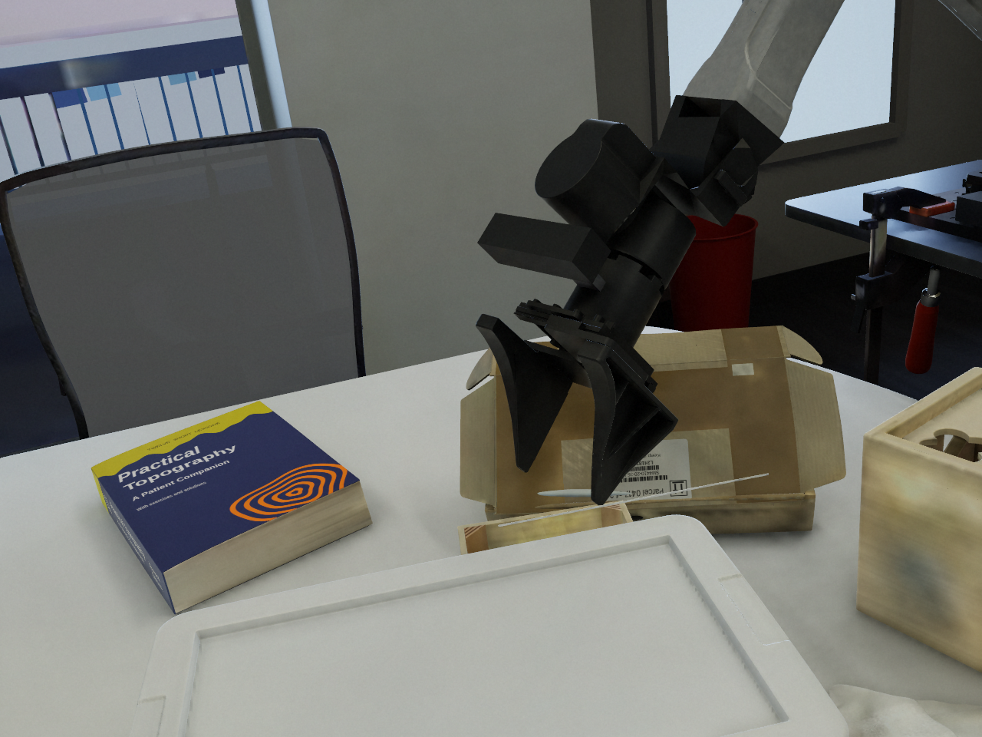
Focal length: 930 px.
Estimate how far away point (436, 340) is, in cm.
253.0
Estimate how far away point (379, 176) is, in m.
2.326
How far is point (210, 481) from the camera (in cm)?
86.0
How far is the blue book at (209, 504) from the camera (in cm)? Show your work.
Actual size ≈ 18.9 cm
Endpoints: (128, 542), (325, 452)
Apparent size = √((325 − 128)² + (542 − 452)²) = 217 px
Depth = focal length × actual size / apparent size = 930 × 18.9 / 217 = 81.0 cm
